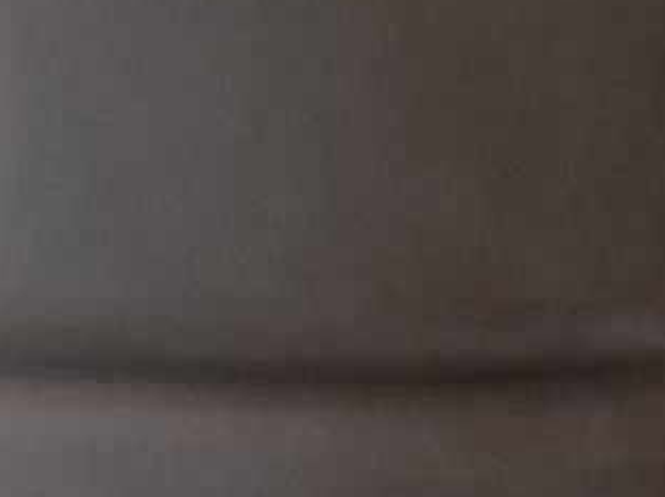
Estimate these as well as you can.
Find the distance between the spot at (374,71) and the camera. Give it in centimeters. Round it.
4 centimeters
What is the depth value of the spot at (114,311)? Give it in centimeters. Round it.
4 centimeters
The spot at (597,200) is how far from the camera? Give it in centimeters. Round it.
5 centimeters
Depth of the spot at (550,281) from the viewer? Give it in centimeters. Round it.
5 centimeters
